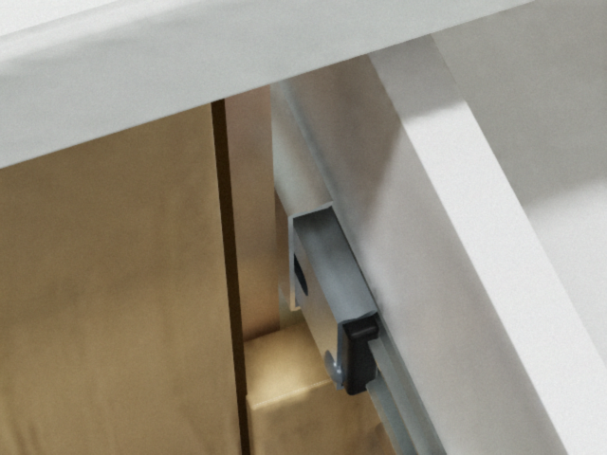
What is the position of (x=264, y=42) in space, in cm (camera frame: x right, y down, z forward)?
(-0.6, -2.9, 29.5)

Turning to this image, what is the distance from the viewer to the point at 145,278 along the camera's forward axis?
1.277ft

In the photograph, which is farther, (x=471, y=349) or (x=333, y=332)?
(x=333, y=332)

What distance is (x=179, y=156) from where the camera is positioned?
1.171ft

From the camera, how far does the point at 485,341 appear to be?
0.342 meters

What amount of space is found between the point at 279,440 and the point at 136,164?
5.57 inches

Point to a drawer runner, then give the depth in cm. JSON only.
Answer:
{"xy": [342, 347], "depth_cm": 42.5}

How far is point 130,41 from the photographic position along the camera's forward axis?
28.2cm

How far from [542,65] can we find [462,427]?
0.402 ft

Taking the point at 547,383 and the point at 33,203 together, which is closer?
the point at 547,383

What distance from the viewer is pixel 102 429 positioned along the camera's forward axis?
0.439 m

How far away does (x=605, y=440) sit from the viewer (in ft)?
1.034

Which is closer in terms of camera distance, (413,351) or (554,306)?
(554,306)

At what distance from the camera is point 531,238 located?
336 mm

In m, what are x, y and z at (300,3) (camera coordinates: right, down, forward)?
(-0.001, -0.035, 0.290)

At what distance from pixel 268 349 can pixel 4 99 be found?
0.627 ft

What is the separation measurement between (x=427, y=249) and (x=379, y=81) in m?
0.034

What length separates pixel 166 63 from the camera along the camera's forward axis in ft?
0.952
